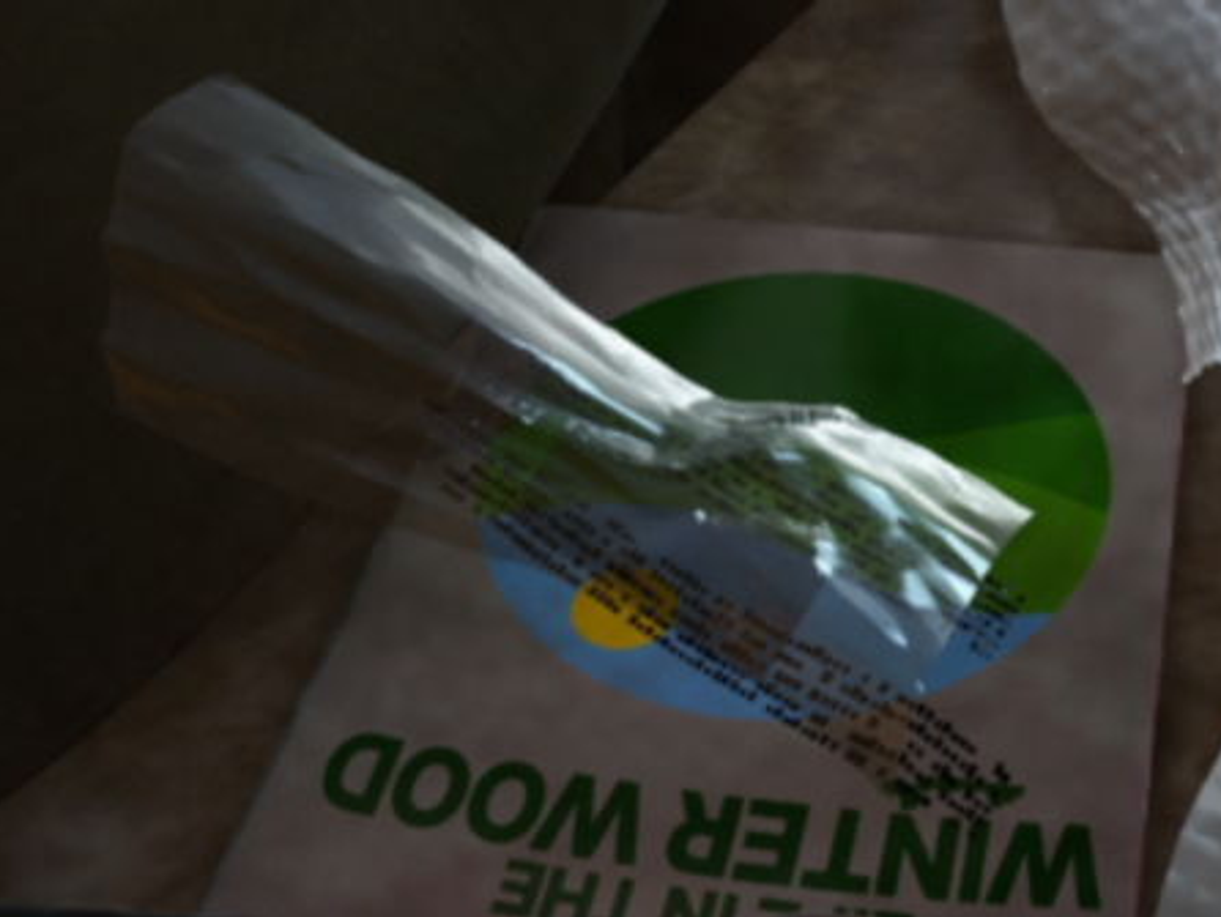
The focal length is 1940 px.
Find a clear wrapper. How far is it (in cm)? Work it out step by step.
Pixel: (381, 379)
Edges: (112, 211), (953, 634)
Size in pixels = sqrt((953 - 112)^2 + (634 - 211)^2) = 941 px
Physical size ≈ 15.8 cm
Depth = focal length * physical size / size in pixels = 1940 * 15.8 / 941 = 32.6 cm
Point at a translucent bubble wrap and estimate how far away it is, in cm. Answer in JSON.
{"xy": [1214, 105], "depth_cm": 42.8}
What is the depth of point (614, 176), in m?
0.837
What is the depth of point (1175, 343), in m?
0.416
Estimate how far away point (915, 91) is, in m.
0.491
